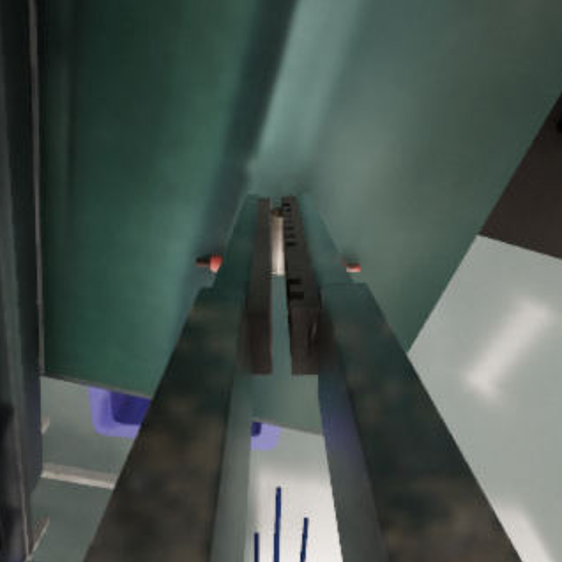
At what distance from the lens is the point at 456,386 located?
3.871 ft

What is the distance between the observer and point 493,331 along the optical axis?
1073 mm

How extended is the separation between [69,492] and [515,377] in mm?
1689

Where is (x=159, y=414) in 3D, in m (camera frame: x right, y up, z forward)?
(-0.010, -0.010, 0.028)

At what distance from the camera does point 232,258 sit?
61 millimetres

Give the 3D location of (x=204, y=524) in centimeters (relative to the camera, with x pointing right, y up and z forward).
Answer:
(-0.5, -1.4, 2.1)

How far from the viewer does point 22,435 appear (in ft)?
0.377

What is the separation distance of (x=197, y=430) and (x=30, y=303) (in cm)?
12.2

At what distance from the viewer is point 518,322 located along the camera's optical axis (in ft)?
3.473

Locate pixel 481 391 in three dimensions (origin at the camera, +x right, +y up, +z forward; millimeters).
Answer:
(648, -356, 1193)

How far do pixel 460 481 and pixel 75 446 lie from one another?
5.241 ft

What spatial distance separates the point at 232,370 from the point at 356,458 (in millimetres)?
12

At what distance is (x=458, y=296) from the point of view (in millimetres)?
1011

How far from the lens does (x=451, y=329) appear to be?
1.068 meters

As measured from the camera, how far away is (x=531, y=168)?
1.687 ft

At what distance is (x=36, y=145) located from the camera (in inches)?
3.71
